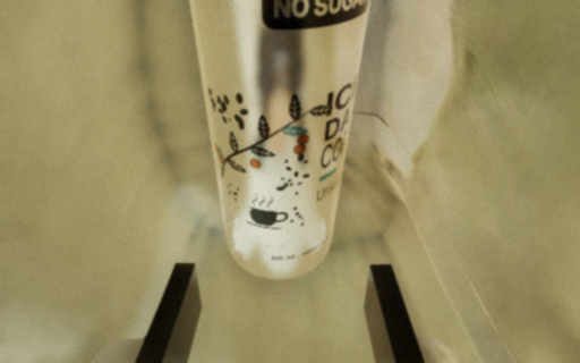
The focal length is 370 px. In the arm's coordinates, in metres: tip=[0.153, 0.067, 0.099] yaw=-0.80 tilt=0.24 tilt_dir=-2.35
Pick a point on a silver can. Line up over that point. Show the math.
Silver can: pixel (298, 66)
Going straight down, the gripper lands at: (282, 224)
Offset right in the image ~ 0.006 m
Offset up in the image ~ 0.068 m
Image right, in the arm's axes = (cos(yaw), sin(yaw)) = (cos(-0.80), sin(-0.80)) = (0.697, -0.717)
Image up, in the arm's axes = (-sin(yaw), cos(yaw)) = (0.717, 0.697)
Move = offset right * image right + offset up * image up = 0.006 * (0.697, -0.717) + 0.068 * (0.717, 0.697) = (0.053, 0.043) m
New position = tip + move = (0.153, 0.067) + (0.053, 0.043) = (0.206, 0.110) m
Length of the move = sqrt(0.053**2 + 0.043**2) = 0.068 m
Lined up before the move (within 0.02 m)? 0.068 >= 0.02, so no
